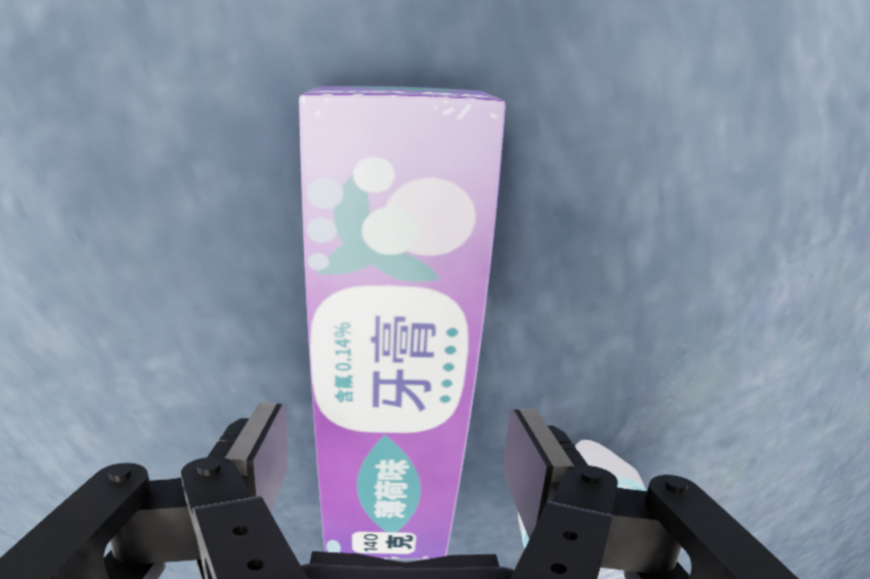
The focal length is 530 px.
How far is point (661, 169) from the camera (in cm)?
16.4
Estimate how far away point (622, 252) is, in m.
0.181
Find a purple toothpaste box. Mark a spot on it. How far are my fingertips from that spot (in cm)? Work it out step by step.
Where the fingertips would meet: at (397, 439), depth ≈ 14.8 cm
Purple toothpaste box: at (388, 388), depth ≈ 16.9 cm
Forward = object depth - fingertip depth = 16.9 - 14.8 = 2.1 cm
Right of the fingertips ≈ -0.2 cm
Down from the fingertips ≈ -1.2 cm
Distance = sqrt(forward^2 + right^2 + down^2) = sqrt(2.1^2 + (-0.2)^2 + (-1.2)^2) = 2.4 cm
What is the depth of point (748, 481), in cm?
24.5
